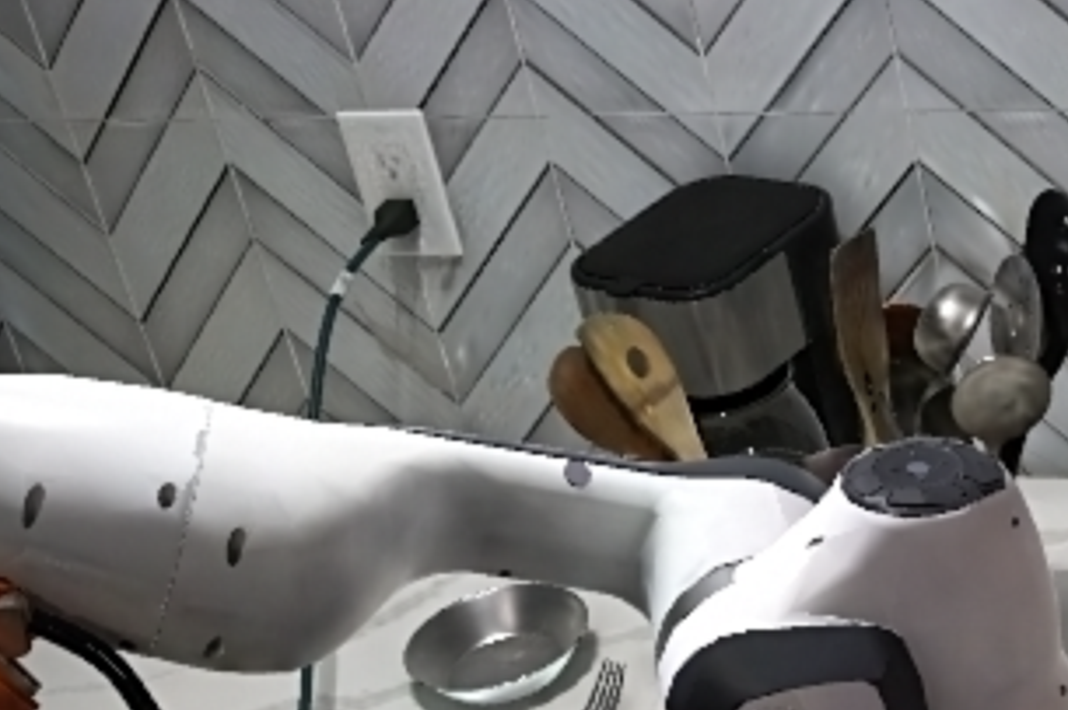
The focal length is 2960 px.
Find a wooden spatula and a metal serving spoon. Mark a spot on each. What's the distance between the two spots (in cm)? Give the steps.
Wooden spatula: at (845, 267), depth ~ 178.6 cm
Metal serving spoon: at (989, 396), depth ~ 181.4 cm
Gap across the image ~ 11.7 cm
Depth gap = 181.4 - 178.6 = 2.8 cm
Distance = sqrt(gap across the image**2 + depth gap**2) = sqrt(11.7**2 + 2.8**2) = 12.0 cm
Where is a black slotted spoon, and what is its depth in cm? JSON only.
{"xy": [1048, 239], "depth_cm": 179.5}
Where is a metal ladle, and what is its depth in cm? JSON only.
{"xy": [950, 323], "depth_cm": 181.2}
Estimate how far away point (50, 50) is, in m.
2.338
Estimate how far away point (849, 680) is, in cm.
124.2
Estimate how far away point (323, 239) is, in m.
2.327
